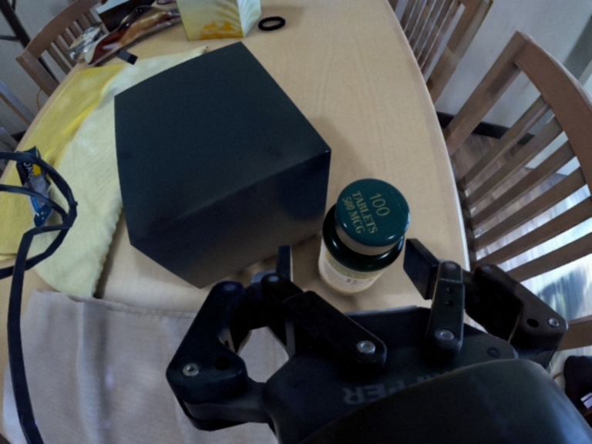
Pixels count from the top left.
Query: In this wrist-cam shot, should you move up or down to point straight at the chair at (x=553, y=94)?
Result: up
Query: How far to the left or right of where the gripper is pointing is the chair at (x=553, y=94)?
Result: 345 millimetres to the right
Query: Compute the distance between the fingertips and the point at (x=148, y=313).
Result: 178 millimetres
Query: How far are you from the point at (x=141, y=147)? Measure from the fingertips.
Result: 148 millimetres
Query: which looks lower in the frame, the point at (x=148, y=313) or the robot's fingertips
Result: the point at (x=148, y=313)
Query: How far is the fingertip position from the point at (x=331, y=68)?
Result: 295 millimetres
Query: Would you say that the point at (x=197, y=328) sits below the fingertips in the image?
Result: yes
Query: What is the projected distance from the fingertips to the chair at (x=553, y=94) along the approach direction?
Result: 138 millimetres
